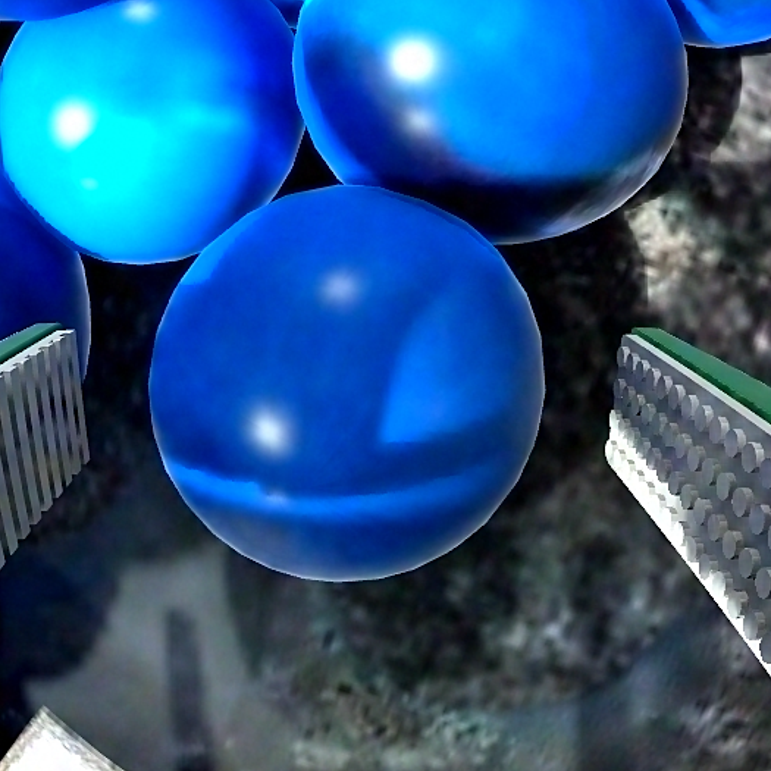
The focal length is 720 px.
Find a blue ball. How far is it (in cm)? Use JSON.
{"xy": [375, 362], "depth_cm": 9.0}
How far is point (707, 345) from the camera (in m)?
0.141
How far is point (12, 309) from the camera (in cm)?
11.3
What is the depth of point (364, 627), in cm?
15.5
